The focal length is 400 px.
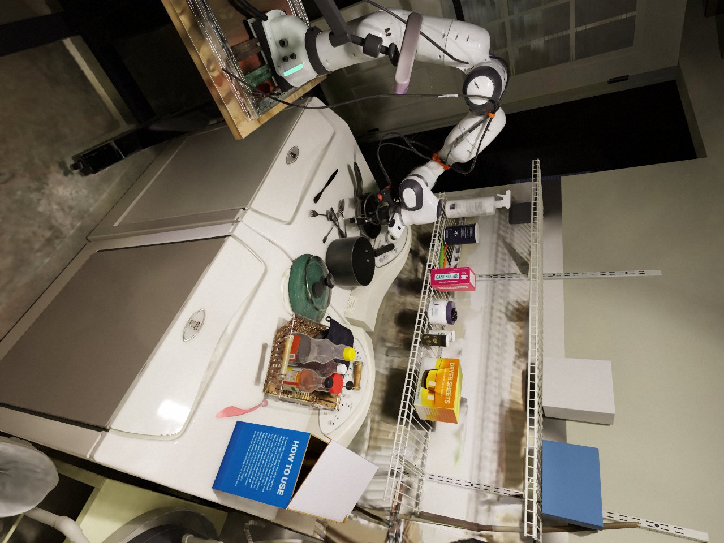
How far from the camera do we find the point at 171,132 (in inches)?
62.20

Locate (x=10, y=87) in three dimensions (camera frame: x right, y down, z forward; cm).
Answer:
(-123.0, -64.2, 138.9)

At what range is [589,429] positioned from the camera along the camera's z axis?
1.317 m

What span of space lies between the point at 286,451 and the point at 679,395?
1239 mm

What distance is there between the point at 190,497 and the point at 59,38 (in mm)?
1905

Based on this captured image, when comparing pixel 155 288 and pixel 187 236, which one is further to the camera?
pixel 187 236

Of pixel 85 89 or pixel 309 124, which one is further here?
pixel 85 89

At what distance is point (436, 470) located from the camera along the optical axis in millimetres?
1438

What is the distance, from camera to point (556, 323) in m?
1.561

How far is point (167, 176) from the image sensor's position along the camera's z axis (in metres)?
1.650

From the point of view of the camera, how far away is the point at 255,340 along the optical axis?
3.657 ft

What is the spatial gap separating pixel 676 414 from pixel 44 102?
2.433 m

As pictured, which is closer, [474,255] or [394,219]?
[394,219]

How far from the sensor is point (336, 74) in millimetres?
2675

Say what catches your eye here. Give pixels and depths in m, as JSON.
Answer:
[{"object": "large white bottle", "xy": [454, 206], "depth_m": 1.723}, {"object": "cardboard box", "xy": [331, 487], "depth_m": 0.964}, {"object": "pink box", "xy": [466, 280], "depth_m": 1.468}, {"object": "white washing machine lid", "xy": [168, 332], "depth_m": 0.974}, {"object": "black pot", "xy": [350, 257], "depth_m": 1.386}]

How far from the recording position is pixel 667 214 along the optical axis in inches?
64.04

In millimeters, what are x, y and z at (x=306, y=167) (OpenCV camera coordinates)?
(-196, -371, 1412)

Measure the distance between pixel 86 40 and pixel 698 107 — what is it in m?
2.620
